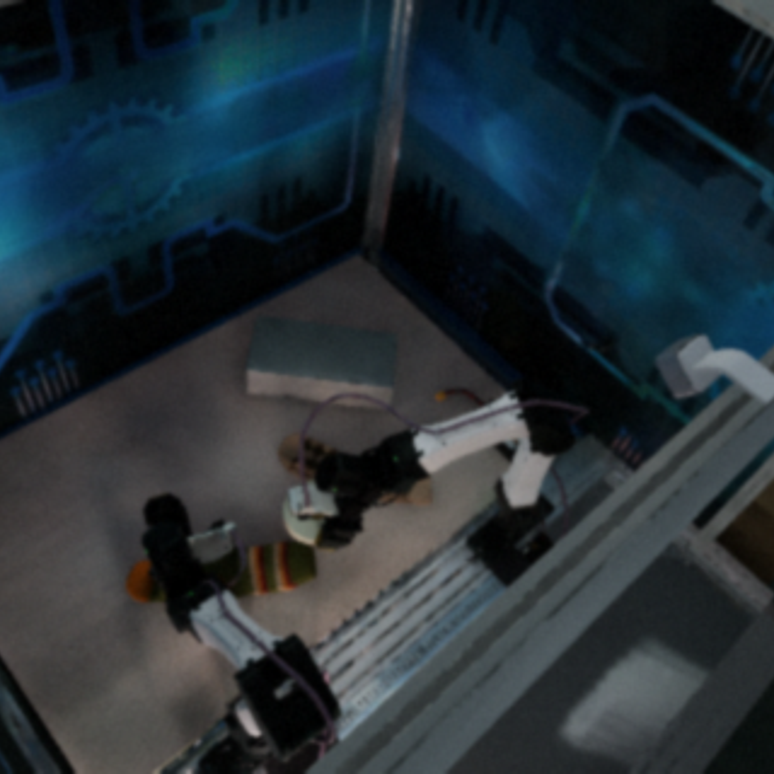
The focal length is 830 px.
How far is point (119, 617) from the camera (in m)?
1.442
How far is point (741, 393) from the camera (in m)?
0.658
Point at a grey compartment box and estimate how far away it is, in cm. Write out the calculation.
Position in the image: (305, 373)
Opposite edges: (249, 353), (393, 371)
Size in the image = sqrt((393 - 249)^2 + (371 - 353)^2) = 145 px
Actual size ≈ 30.4 cm
Depth = focal length * actual size / size in the image = 830 * 30.4 / 145 = 174.0 cm
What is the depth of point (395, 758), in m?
0.454
